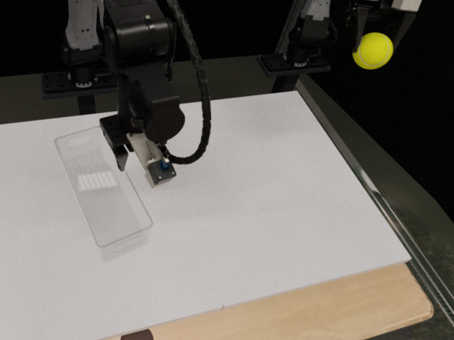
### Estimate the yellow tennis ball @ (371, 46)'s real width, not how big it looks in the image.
2.3 inches

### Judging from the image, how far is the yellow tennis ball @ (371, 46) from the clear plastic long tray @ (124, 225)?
22.1 inches

